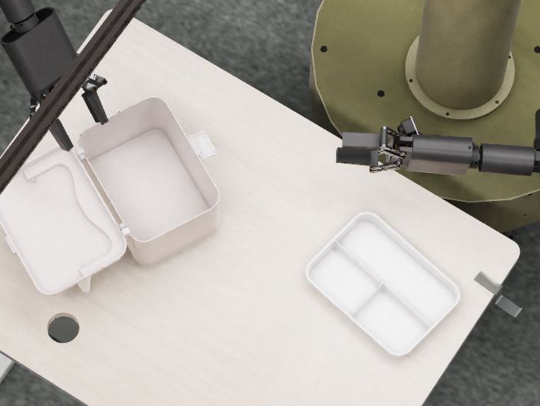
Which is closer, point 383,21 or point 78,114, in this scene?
point 78,114

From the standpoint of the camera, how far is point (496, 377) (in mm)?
5059

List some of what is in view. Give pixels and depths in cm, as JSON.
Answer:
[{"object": "white divided container", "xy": [404, 315], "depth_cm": 443.7}]

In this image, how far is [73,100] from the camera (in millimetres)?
4569

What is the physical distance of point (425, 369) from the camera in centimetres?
440.6

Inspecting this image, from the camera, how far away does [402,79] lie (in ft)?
16.019

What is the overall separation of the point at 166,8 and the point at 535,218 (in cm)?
86.3

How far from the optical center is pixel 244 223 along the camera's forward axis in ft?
14.741

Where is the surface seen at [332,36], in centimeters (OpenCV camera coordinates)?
(11.0, -29.2, 491.1)

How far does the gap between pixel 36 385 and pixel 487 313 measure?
83.2 cm

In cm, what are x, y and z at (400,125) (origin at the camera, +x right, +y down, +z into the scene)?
(20.5, -12.1, 439.7)

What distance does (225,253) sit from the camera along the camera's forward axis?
4.474m

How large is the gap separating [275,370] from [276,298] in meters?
0.120

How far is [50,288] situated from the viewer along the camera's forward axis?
4361mm

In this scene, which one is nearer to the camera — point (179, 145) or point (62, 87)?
point (62, 87)

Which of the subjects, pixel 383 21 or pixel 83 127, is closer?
pixel 83 127

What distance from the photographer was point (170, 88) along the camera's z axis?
4578mm

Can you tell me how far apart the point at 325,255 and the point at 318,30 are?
590 mm
